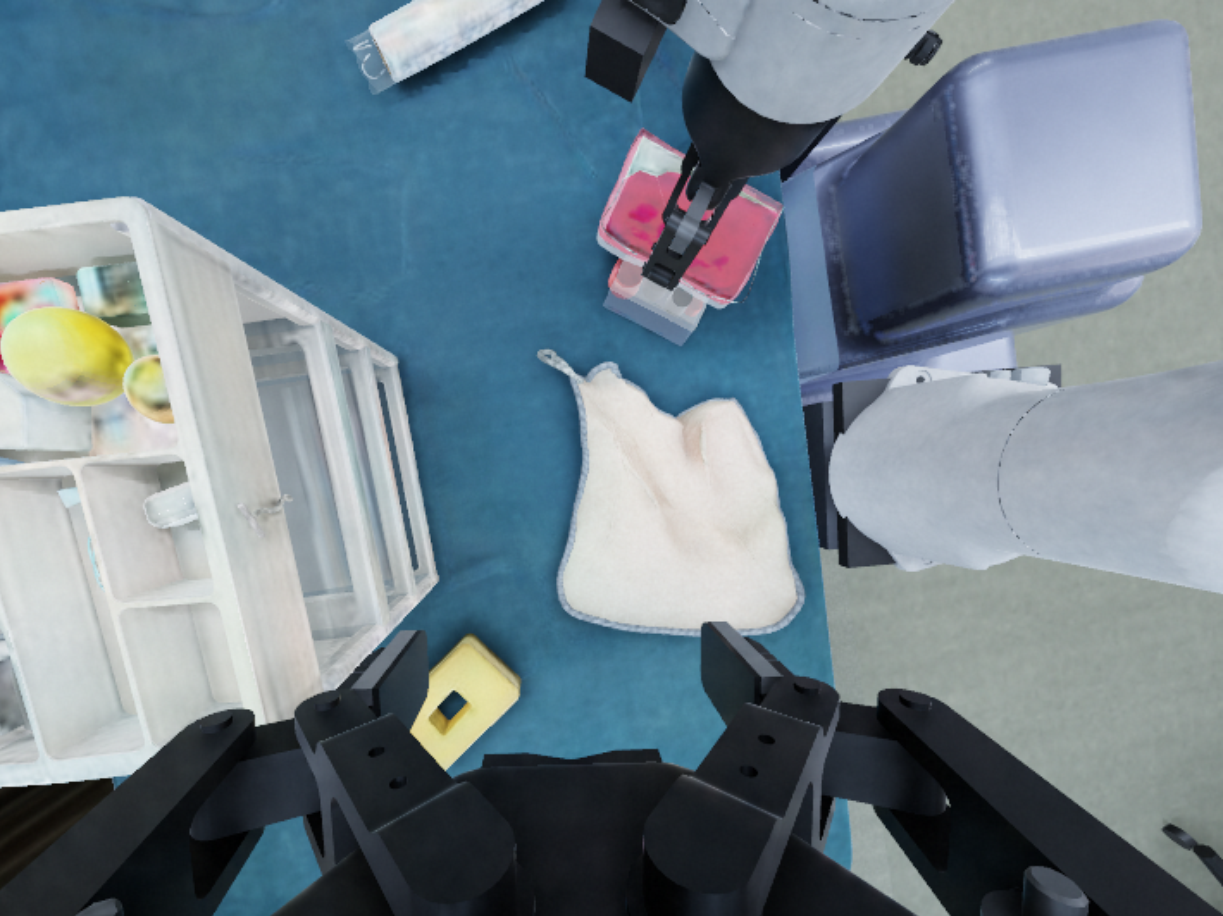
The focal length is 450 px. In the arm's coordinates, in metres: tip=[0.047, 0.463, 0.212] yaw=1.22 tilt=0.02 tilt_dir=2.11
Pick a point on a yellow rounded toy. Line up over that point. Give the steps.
Yellow rounded toy: pixel (66, 369)
Where the gripper would land: (553, 526)
Error right in the picture ≈ -0.173 m
Error up in the picture ≈ 0.097 m
Picture right, in the arm's axes = (cos(yaw), sin(yaw)) = (cos(1.22), sin(1.22)) = (0.344, 0.939)
Picture up, in the arm's axes = (-sin(yaw), cos(yaw)) = (-0.939, 0.344)
Move = error right · picture right + error up · picture up = -0.173 · (0.344, 0.939) + 0.097 · (-0.939, 0.344) = (-0.151, -0.129) m
New position = tip + move = (0.047, 0.463) + (-0.151, -0.129) = (-0.104, 0.334) m
Length of the move = √((-0.151)² + (-0.129)²) = 0.199 m
Lined up before moving (within 0.02 m)? 0.199 ≥ 0.02, so no
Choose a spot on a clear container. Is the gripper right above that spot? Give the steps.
Clear container: pixel (657, 310)
Where the gripper would land: (553, 526)
Error right in the picture ≈ 0.091 m
Error up in the picture ≈ 0.184 m
Picture right, in the arm's axes = (cos(yaw), sin(yaw)) = (cos(1.22), sin(1.22)) = (0.344, 0.939)
Picture up, in the arm's axes = (-sin(yaw), cos(yaw)) = (-0.939, 0.344)
Move = error right · picture right + error up · picture up = 0.091 · (0.344, 0.939) + 0.184 · (-0.939, 0.344) = (-0.141, 0.149) m
New position = tip + move = (0.047, 0.463) + (-0.141, 0.149) = (-0.094, 0.612) m
Length of the move = √((-0.141)² + 0.149²) = 0.205 m
Lined up (within 0.02 m)? 0.205 ≥ 0.02, so no
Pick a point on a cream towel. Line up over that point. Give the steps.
Cream towel: pixel (658, 544)
Where the gripper would land: (553, 526)
Error right in the picture ≈ 0.092 m
Error up in the picture ≈ -0.016 m
Picture right, in the arm's axes = (cos(yaw), sin(yaw)) = (cos(1.22), sin(1.22)) = (0.344, 0.939)
Picture up, in the arm's axes = (-sin(yaw), cos(yaw)) = (-0.939, 0.344)
Move = error right · picture right + error up · picture up = 0.092 · (0.344, 0.939) + (-0.016) · (-0.939, 0.344) = (0.047, 0.081) m
New position = tip + move = (0.047, 0.463) + (0.047, 0.081) = (0.094, 0.544) m
Length of the move = √(0.047² + 0.081²) = 0.094 m
Lined up before moving (within 0.02 m)? 0.094 ≥ 0.02, so no
